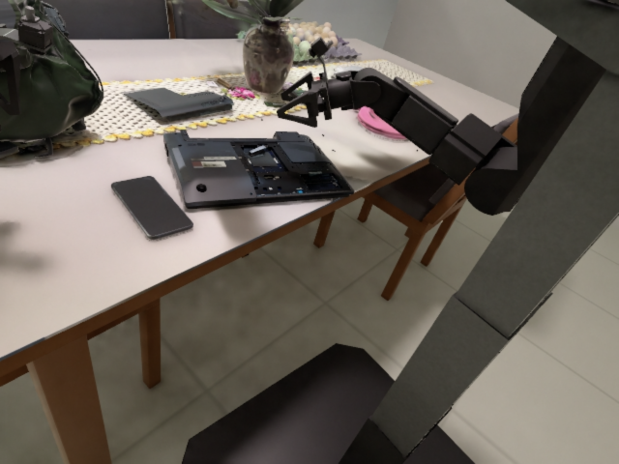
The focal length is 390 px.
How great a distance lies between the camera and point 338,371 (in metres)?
1.110

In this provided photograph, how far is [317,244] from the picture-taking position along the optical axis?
1903 millimetres

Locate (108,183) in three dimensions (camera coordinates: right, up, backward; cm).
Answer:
(-35.7, 8.7, -69.6)

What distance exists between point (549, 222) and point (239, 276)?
1394mm

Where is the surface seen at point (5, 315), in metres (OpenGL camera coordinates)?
(-0.358, -0.099, -0.461)

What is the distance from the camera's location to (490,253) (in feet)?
1.367

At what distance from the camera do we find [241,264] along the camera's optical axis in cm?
170.4

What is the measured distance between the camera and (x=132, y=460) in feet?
3.426

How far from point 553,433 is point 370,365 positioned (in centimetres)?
80.9

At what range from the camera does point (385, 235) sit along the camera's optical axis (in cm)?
212.2

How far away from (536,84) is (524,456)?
4.179 feet

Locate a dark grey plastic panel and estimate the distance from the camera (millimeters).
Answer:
(207, 111), 989 millimeters

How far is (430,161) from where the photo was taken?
2.546ft

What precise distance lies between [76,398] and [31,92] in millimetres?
546

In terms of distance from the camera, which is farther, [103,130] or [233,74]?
[233,74]

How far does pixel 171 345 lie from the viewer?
1.330 metres

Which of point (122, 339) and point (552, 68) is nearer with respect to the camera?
point (552, 68)

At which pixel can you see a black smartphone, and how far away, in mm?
(150,205), 661 mm

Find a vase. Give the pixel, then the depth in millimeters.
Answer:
(268, 59), 1115 millimeters

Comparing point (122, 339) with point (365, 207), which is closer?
point (122, 339)
